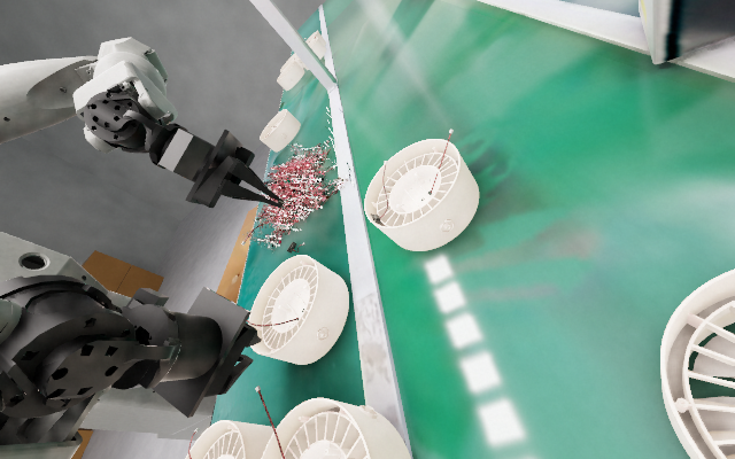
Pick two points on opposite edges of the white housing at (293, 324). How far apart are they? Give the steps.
Physical span ≈ 13.0 cm
Opposite edges: (276, 359), (323, 265)
Span in pixels = √((323 - 276)² + (359 - 265)²) = 105 px
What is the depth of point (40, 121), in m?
0.56
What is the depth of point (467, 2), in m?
0.69
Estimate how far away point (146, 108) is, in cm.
36.4
